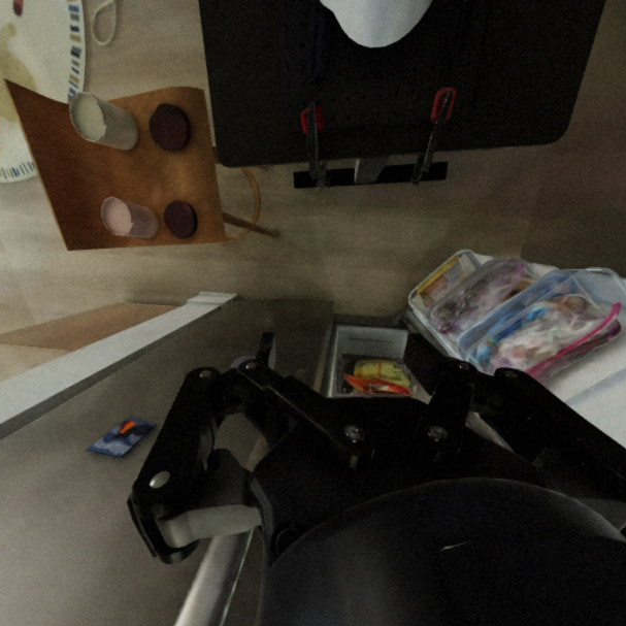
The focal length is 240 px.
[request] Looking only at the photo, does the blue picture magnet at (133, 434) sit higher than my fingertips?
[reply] no
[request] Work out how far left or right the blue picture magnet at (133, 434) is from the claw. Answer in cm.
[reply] left by 29.2
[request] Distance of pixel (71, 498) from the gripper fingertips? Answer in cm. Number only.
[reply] 39.2
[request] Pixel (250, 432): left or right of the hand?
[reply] left
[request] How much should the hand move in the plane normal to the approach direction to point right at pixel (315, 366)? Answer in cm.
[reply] right by 1.8 and down by 25.3
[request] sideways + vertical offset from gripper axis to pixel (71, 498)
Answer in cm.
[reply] left by 30.8 and down by 23.8
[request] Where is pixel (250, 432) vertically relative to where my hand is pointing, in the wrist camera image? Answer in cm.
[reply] down by 24.1
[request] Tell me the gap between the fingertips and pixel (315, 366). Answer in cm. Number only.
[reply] 44.1
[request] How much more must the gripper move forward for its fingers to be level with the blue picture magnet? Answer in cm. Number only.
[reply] 15.0
